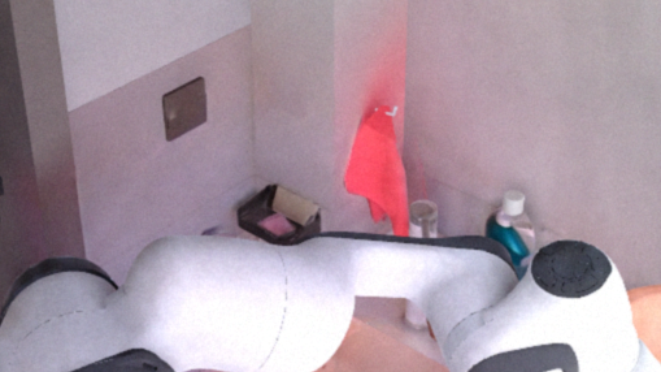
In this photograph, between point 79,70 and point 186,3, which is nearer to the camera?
point 79,70

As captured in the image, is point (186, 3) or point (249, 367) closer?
point (249, 367)

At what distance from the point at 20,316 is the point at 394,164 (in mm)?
1192

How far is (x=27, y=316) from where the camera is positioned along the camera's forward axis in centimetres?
101.8

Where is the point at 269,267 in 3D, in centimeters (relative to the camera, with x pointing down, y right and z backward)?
(6.5, -4.9, -102.5)

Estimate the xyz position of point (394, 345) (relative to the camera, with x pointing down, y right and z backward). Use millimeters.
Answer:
(267, 107, -2144)

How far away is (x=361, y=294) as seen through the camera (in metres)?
1.193

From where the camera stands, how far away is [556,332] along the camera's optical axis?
3.722 feet

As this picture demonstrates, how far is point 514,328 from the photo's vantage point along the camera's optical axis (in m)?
1.137

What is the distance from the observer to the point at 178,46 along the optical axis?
2.007 metres

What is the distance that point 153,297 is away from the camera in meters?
0.988

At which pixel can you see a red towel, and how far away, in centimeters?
(375, 164), 216.6 centimeters

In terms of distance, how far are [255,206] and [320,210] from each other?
0.420ft

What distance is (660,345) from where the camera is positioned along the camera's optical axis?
1562mm

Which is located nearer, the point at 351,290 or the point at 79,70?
the point at 351,290

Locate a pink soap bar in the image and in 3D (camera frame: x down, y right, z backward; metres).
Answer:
(279, 225), at (0.068, -0.087, -2.204)

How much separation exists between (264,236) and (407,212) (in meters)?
0.251

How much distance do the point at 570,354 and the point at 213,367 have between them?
33.2 centimetres

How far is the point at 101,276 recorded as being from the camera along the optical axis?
107.5 cm
